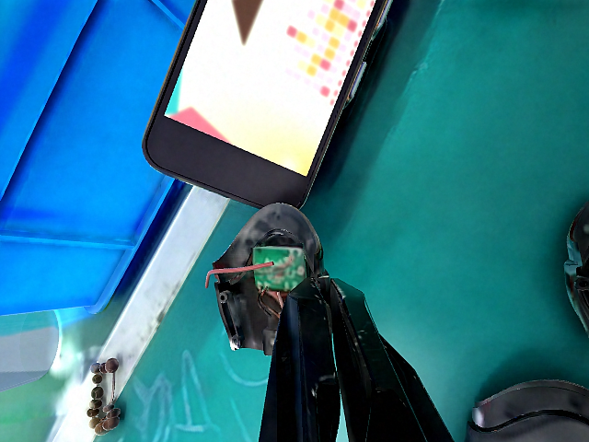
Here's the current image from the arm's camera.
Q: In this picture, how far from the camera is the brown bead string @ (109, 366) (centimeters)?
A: 20.5 centimeters
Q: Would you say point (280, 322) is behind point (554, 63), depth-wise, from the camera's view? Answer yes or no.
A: No
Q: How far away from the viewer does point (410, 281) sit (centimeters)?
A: 13.9 centimeters
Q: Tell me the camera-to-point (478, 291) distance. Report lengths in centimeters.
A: 12.7 centimeters
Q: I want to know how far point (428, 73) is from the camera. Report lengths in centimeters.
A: 15.1 centimeters
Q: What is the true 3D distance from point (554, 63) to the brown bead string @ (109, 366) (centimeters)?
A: 32.1 centimeters
